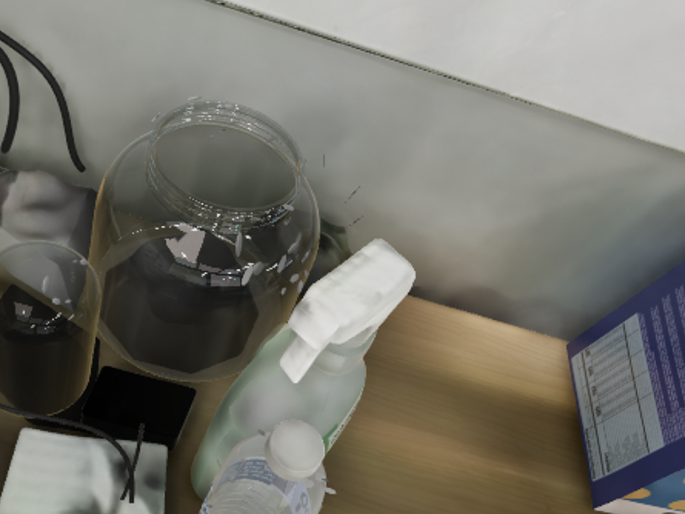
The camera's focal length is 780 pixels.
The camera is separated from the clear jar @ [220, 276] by 54.0cm.
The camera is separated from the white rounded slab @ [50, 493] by 52.2cm.
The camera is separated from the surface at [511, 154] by 67.5cm.
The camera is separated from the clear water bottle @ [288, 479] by 41.1cm.
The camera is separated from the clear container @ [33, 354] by 50.8cm.
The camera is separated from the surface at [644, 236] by 73.2cm.
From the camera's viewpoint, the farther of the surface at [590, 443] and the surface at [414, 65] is the surface at [590, 443].
